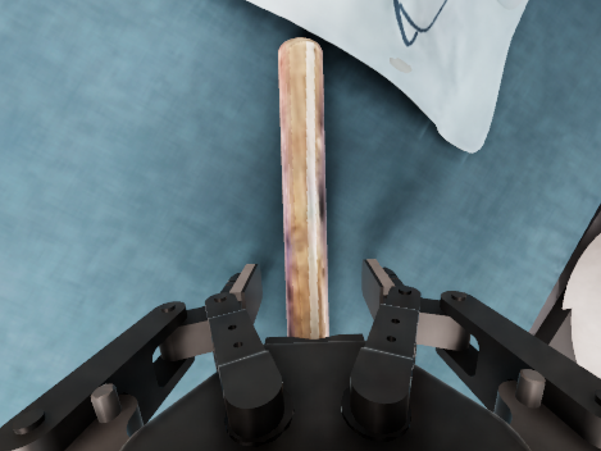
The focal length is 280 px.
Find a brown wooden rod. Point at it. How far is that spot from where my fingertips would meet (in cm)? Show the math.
Where the fingertips would meet: pixel (311, 280), depth: about 15.4 cm
Brown wooden rod: pixel (300, 128), depth: about 14.0 cm
Ahead = object depth - fingertip depth = 14.0 - 15.4 = -1.4 cm
Right of the fingertips: about -0.6 cm
Down from the fingertips: about -7.8 cm
Distance = sqrt(ahead^2 + right^2 + down^2) = sqrt((-1.4)^2 + (-0.6)^2 + (-7.8)^2) = 7.9 cm
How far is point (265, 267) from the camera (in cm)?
16.7
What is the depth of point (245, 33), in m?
0.157
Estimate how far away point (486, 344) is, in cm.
8.4
